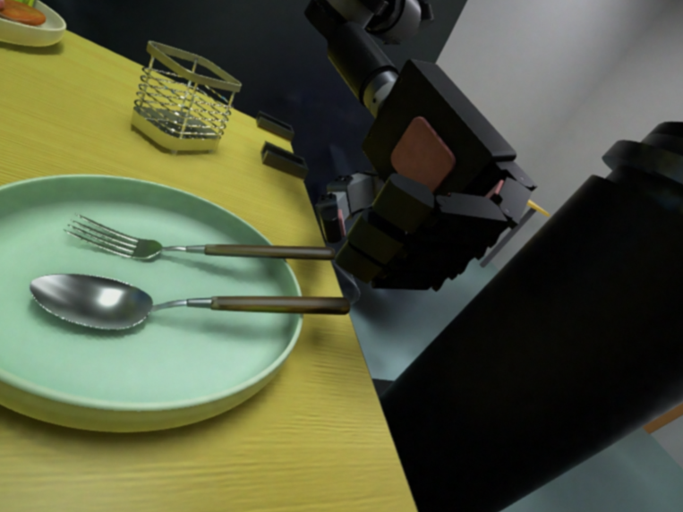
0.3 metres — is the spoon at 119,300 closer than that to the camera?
yes

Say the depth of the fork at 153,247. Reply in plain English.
The fork at 153,247 sits about 0.272 metres away.

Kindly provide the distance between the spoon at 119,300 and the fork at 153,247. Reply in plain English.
Close to 0.061 metres.

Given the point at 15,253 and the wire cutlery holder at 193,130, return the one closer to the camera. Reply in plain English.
The point at 15,253, it seems.

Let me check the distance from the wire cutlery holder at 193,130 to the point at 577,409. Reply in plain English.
~0.554 metres

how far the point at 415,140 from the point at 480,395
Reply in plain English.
Approximately 0.238 metres.

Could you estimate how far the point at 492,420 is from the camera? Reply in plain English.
Depth: 0.293 metres.

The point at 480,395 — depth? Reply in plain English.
Approximately 0.300 metres.

